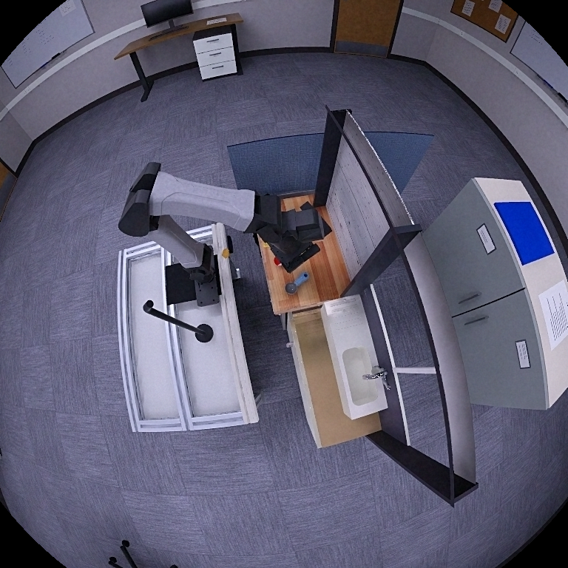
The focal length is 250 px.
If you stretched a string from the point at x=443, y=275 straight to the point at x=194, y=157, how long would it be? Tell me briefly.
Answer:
72.2 inches or so.
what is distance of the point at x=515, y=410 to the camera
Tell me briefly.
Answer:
39.7 inches or so.
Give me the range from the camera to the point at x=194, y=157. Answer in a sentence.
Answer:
The point at x=194, y=157 sits about 64.5 inches away.
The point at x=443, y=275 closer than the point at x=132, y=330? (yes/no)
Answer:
No
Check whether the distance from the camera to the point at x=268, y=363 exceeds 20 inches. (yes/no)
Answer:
Yes
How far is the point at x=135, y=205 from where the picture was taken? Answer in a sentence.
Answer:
The depth is 12.8 inches.
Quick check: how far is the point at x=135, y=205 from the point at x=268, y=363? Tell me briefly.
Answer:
~39.9 inches
